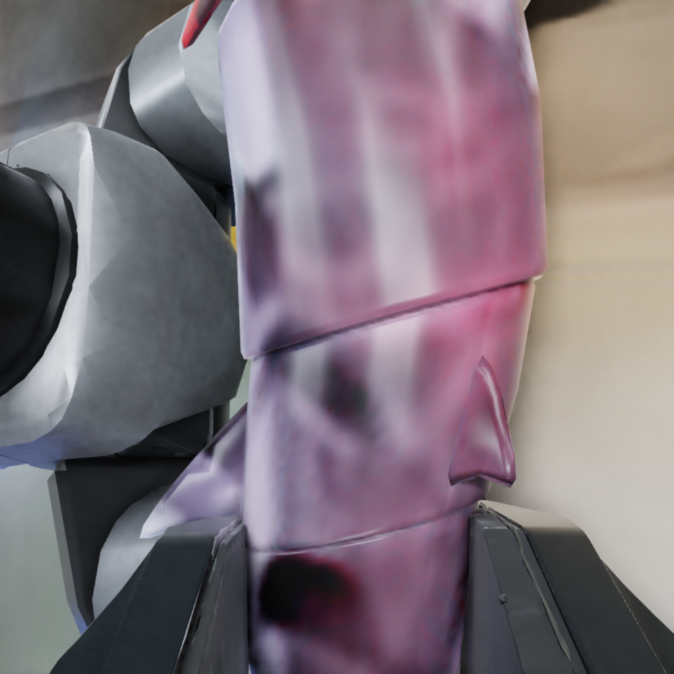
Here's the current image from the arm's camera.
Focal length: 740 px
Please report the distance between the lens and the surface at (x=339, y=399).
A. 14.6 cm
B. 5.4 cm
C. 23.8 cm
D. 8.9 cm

D. 8.9 cm

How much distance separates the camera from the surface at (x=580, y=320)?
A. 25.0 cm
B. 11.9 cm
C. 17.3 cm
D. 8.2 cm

B. 11.9 cm

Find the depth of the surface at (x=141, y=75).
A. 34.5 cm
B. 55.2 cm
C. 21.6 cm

A. 34.5 cm

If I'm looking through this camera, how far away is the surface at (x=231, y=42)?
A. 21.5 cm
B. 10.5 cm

B. 10.5 cm

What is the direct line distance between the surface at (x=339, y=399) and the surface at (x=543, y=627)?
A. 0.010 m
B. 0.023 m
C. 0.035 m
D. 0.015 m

C. 0.035 m

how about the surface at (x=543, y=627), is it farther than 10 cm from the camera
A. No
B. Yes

A. No

